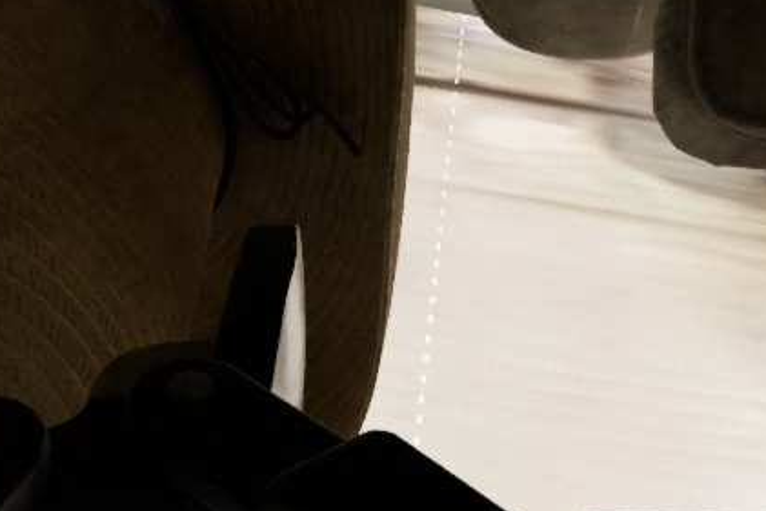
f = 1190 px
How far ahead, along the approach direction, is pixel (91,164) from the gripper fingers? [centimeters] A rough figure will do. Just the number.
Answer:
7
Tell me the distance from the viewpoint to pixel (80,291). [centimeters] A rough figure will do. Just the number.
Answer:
23
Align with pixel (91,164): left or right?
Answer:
left
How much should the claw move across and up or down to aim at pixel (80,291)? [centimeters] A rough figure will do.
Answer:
9 left, 3 down
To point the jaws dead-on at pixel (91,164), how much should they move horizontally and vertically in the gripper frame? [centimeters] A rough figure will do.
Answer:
9 left, 1 down
